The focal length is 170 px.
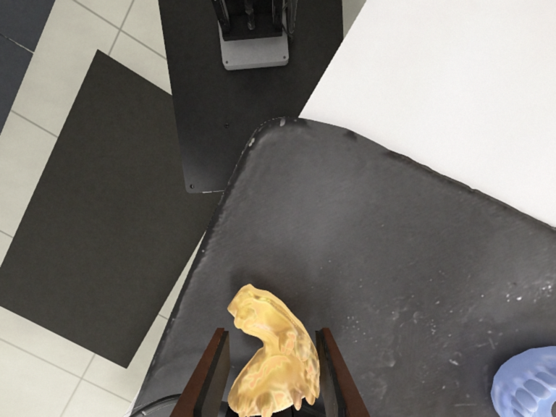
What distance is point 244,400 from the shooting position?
93 millimetres

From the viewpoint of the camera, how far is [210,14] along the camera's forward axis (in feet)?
1.41

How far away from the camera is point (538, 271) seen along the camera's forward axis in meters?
0.12

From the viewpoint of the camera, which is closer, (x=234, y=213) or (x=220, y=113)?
(x=234, y=213)

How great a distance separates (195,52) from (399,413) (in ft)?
2.35

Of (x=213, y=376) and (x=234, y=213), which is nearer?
(x=213, y=376)

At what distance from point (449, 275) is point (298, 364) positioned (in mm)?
118

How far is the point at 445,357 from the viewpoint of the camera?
124 mm

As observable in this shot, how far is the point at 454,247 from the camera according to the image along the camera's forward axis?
0.375 ft

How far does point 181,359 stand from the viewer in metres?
0.12

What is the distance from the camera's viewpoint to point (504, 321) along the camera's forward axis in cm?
12.1

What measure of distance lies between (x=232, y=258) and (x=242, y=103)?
18.53 inches

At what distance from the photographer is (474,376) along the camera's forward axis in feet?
0.41

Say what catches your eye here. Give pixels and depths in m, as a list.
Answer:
- black handpiece cable [171, 398]: 0.104 m
- yellow dental cast [268, 378]: 0.096 m

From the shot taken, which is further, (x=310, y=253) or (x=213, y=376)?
(x=310, y=253)

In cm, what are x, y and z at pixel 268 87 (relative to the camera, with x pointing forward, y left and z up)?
(45.0, 2.4, 32.6)

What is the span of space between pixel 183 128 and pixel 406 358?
0.59 metres

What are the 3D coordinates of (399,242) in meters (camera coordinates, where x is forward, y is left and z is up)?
(0.114, -0.083, -0.023)
